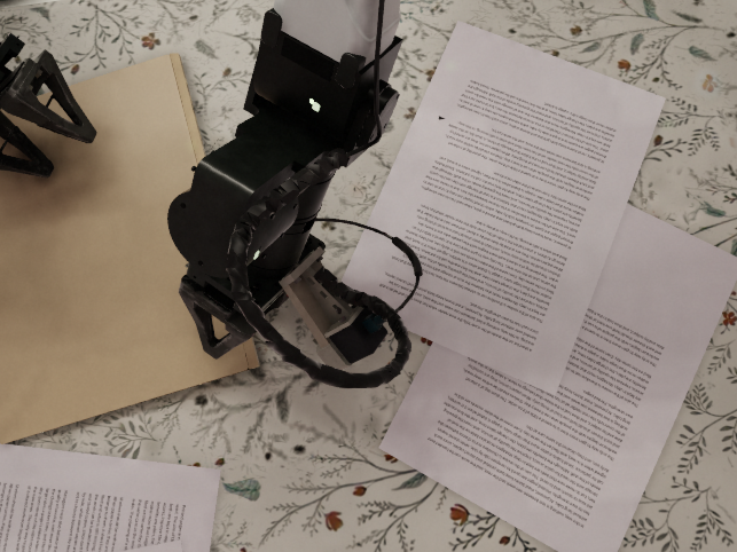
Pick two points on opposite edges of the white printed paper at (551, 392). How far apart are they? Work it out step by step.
Physical size ≈ 29.7 cm
Edges: (491, 513), (642, 210)
Size in the image = sqrt((642 - 491)^2 + (513 - 210)^2) = 339 px
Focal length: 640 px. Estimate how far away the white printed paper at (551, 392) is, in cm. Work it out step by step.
Distance from the camera = focal length * physical size / size in the image = 640 * 29.7 / 339 = 56.1 cm
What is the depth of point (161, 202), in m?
0.592
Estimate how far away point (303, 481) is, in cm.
55.0
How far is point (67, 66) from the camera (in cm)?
64.0
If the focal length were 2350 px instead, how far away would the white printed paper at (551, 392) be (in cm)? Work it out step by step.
Distance from the camera = focal length * physical size / size in the image = 2350 * 29.7 / 339 = 205.9 cm
